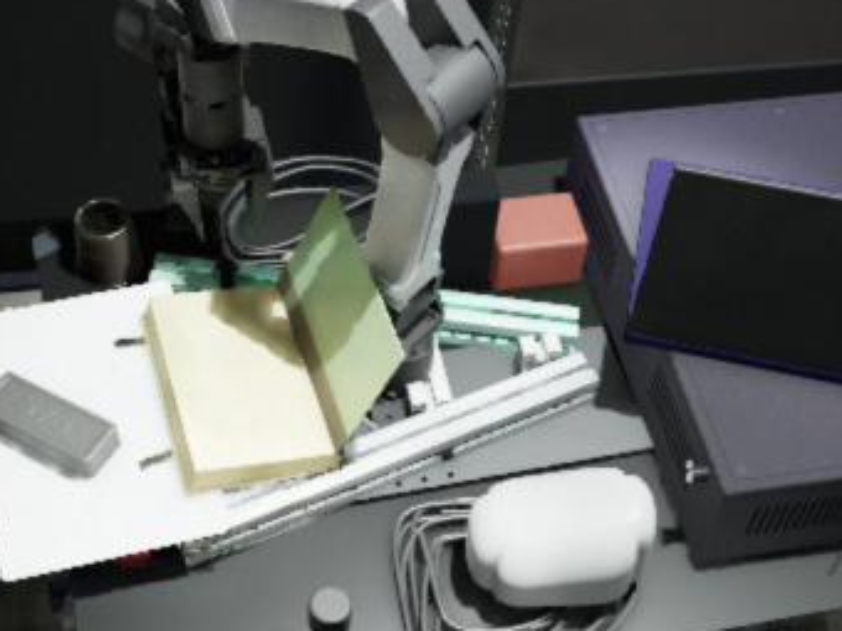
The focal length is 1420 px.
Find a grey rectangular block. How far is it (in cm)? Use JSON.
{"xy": [65, 434], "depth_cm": 125.7}
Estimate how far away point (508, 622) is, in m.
1.255
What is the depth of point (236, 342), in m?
1.330
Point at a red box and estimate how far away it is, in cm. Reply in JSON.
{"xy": [538, 256], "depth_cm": 144.2}
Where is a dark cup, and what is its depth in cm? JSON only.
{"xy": [97, 246], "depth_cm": 142.9}
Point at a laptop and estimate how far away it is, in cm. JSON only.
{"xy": [838, 283], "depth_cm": 118.4}
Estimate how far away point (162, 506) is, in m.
1.245
